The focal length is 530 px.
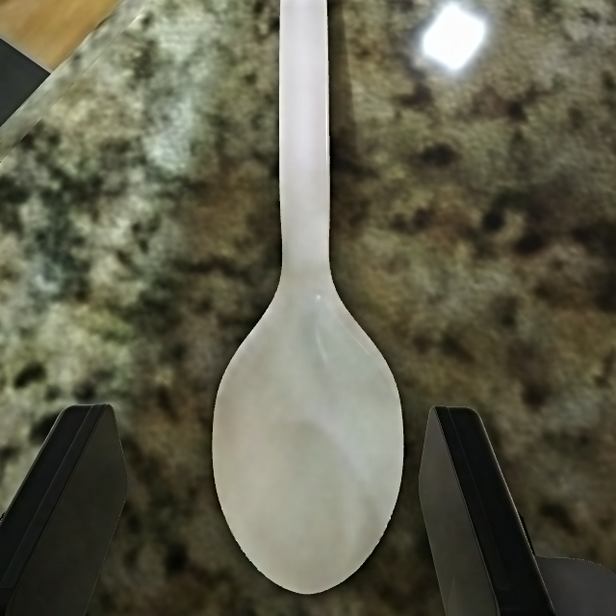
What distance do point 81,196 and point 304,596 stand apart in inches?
3.91

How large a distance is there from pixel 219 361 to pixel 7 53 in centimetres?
149.0

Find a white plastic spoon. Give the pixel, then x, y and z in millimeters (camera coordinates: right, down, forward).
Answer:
(295, 471), at (-2, 32, 105)

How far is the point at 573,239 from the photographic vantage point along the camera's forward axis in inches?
4.67

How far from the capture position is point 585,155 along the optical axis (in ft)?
0.41

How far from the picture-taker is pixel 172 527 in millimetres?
107

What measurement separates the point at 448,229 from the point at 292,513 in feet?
0.23

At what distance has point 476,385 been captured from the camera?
0.11 m

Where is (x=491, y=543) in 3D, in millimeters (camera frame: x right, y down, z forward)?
(22, 28, 64)

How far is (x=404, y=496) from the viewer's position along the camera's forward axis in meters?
0.11

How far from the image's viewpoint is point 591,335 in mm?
114

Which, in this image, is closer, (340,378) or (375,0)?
(340,378)

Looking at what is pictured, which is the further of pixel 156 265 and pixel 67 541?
pixel 156 265

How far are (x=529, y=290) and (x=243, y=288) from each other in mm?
63

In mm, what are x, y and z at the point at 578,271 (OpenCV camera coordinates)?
(60, -8, 117)

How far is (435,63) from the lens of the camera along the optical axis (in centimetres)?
13.0

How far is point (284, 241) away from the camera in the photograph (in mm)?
110

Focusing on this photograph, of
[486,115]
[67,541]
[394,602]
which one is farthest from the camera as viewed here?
[486,115]
